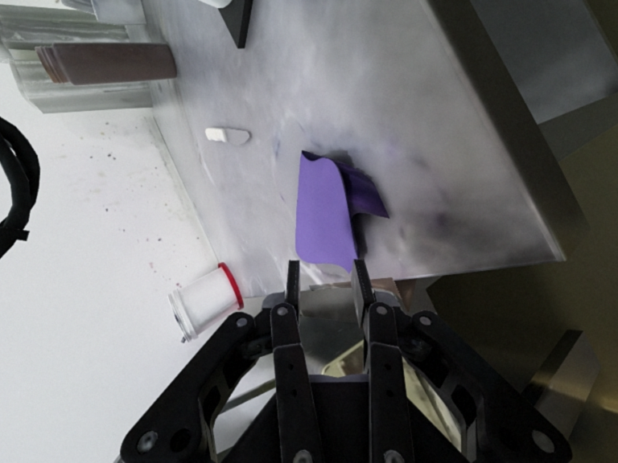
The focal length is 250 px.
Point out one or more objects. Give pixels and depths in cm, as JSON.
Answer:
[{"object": "open brown bottle", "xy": [91, 66], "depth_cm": 40.3}, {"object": "white plastic bucket", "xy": [198, 315], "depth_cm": 77.1}, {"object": "purple cloth", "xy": [340, 188], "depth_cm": 17.5}, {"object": "white handled knife", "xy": [218, 136], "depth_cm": 37.4}]

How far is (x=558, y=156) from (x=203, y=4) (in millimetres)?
399

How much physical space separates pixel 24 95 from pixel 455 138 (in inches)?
43.87

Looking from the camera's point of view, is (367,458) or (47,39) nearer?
(367,458)

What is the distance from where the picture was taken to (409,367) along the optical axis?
0.54m

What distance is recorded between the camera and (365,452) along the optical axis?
0.07 meters

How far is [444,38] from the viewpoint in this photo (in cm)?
10.6

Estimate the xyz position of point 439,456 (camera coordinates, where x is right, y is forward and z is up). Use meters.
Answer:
(0.039, 0.074, -0.067)

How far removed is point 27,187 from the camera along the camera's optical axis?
0.10 m

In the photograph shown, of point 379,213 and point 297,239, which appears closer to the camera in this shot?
point 379,213

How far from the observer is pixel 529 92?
1.836 ft

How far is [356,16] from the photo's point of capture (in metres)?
0.14

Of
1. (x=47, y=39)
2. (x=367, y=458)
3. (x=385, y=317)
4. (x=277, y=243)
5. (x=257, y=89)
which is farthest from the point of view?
(x=47, y=39)

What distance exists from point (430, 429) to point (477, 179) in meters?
0.10

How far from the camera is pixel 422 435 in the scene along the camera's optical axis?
7.9cm

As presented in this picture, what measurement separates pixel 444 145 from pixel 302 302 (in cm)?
97.1

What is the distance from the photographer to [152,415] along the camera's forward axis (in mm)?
81

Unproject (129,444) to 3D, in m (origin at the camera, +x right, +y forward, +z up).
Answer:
(-0.054, 0.075, -0.064)
